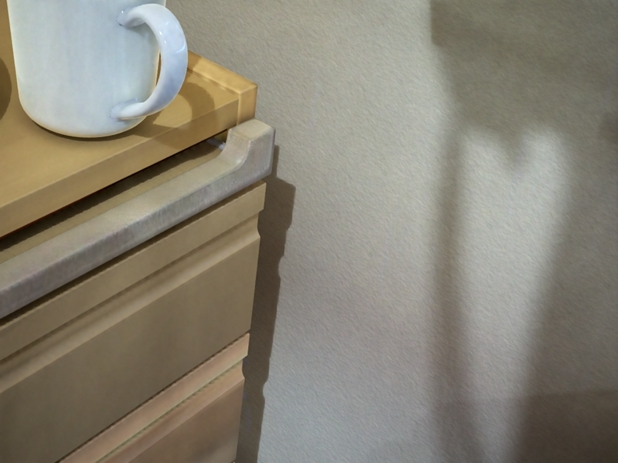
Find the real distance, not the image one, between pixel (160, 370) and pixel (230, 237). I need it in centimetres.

10.3

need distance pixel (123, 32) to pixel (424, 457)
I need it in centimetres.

47.8

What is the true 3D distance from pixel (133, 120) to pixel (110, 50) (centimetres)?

5.4

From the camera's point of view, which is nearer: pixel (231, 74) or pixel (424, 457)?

pixel (231, 74)

